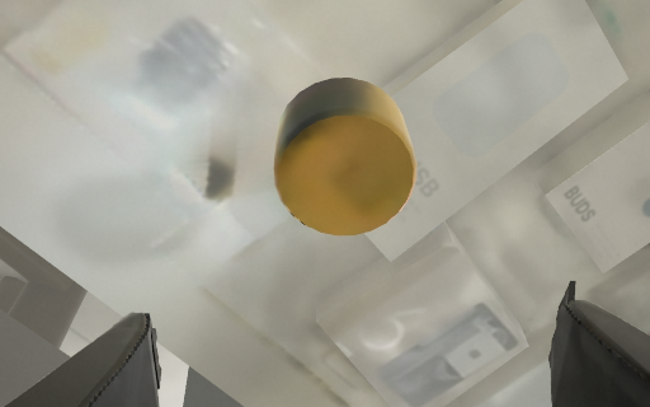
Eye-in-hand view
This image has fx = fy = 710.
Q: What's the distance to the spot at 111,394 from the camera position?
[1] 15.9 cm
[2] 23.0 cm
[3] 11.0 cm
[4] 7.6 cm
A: [4]
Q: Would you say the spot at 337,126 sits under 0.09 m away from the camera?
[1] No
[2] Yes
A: [1]
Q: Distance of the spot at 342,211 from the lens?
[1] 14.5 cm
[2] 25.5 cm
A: [1]
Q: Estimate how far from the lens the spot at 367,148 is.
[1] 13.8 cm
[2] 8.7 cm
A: [1]
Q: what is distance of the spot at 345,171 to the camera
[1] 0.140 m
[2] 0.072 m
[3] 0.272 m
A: [1]
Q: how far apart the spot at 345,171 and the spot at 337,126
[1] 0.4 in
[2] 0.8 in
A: [1]
